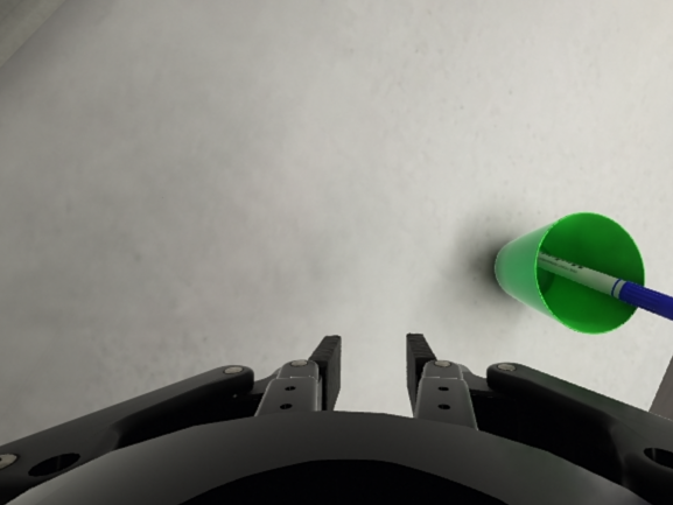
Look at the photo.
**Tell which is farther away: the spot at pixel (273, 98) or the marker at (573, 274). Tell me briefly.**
The spot at pixel (273, 98), by depth.

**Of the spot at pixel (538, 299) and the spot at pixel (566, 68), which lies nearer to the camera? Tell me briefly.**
The spot at pixel (538, 299) is closer.

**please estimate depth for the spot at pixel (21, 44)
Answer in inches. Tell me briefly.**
Roughly 10.7 inches from the viewpoint.

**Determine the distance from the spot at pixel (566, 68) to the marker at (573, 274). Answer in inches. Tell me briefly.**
Close to 8.3 inches.

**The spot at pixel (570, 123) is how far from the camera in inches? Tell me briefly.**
That's 10.2 inches.

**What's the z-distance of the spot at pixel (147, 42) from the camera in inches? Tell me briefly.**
The camera is 10.7 inches from the spot at pixel (147, 42).

